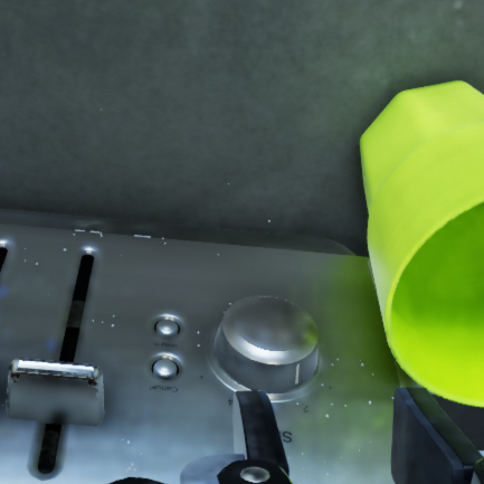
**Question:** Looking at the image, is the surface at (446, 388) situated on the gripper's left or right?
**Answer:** Right.

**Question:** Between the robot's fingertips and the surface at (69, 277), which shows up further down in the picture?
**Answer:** The robot's fingertips.

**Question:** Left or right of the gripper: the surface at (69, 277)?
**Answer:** Left.

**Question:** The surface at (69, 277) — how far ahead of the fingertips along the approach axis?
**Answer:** 0.118 m.

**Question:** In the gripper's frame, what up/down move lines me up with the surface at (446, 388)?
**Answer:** Down by 0.020 m.

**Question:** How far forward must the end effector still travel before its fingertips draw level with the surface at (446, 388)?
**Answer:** 0.083 m.

